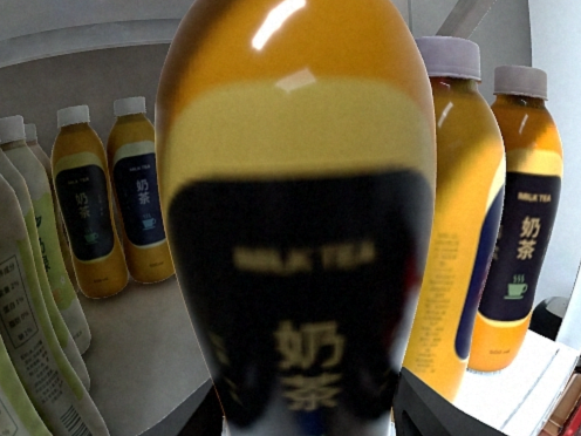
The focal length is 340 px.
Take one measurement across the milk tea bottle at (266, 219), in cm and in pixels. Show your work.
Actual size ≈ 5.5 cm
Opposite edges: (163, 219), (433, 219)
Size in pixels = 433 - 163 = 270 px
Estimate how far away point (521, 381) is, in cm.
21.7
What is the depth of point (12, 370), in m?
0.085
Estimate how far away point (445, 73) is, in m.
0.130
